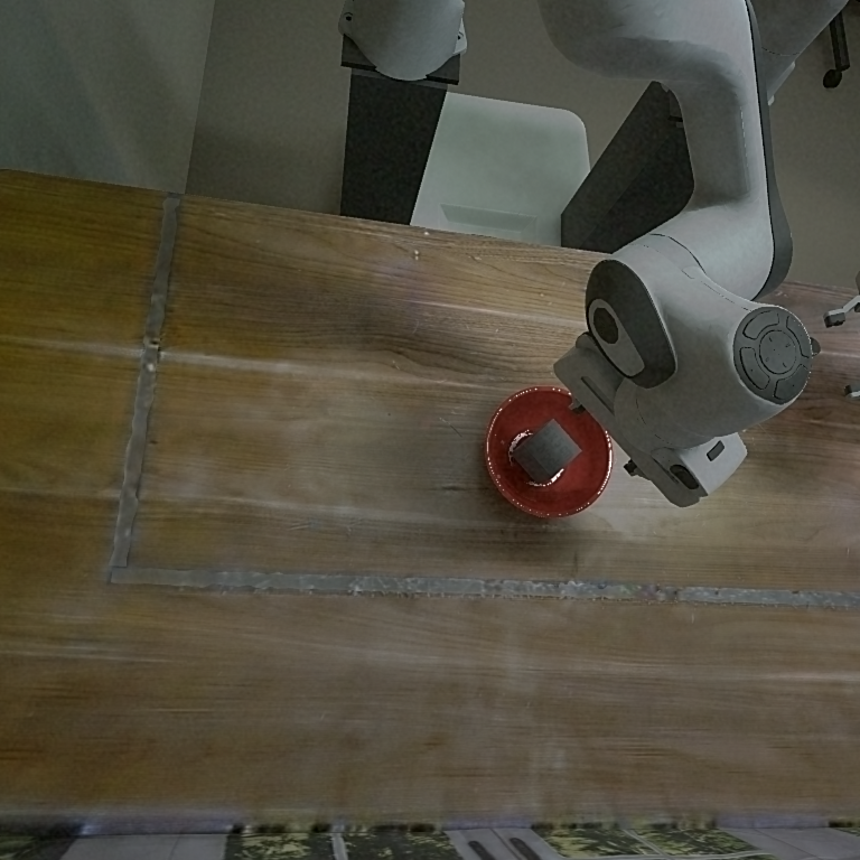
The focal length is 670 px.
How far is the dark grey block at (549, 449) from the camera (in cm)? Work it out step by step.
Physical size ≈ 7.0 cm
Opposite edges: (526, 470), (566, 434)
Size in pixels = sqrt((566 - 526)^2 + (470 - 434)^2) = 54 px
Distance from the camera = focal length * physical size / size in pixels = 670 * 7.0 / 54 = 86.9 cm
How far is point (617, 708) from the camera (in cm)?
81.1
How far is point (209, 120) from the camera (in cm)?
182.6
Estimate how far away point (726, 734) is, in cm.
82.8
